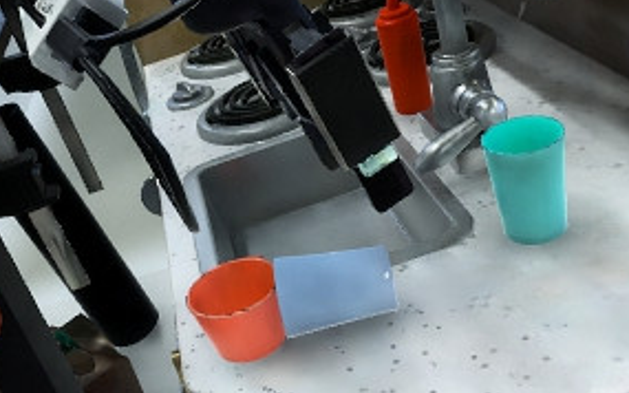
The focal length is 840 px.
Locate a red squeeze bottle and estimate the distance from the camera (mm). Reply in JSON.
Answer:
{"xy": [411, 85], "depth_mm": 711}

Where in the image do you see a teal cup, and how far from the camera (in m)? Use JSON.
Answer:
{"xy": [519, 177], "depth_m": 0.495}

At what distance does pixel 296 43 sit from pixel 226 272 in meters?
0.186

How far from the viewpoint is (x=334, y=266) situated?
0.478m

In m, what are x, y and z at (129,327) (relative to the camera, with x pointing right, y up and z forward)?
(-0.339, -0.240, 1.497)

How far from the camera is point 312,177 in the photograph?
762mm

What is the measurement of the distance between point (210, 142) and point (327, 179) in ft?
0.385

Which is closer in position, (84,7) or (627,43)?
(84,7)

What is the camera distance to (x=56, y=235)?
0.669 metres

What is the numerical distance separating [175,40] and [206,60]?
0.389 ft

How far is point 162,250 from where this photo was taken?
1800 mm

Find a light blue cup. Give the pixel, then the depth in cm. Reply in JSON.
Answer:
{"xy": [334, 274], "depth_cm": 47.5}

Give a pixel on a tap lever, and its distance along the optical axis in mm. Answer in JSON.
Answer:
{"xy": [486, 107], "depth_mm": 585}

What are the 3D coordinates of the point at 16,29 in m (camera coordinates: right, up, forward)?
(-0.302, 0.169, 0.834)

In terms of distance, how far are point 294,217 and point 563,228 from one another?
0.295 metres

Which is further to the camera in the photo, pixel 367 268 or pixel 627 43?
pixel 627 43

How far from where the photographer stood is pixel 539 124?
52.0cm

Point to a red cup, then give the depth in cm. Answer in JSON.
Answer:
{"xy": [235, 321], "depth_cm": 46.5}

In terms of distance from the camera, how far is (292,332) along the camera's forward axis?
0.480 metres

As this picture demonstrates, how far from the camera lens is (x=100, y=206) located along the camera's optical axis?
2078 millimetres

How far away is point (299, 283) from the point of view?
47.3cm
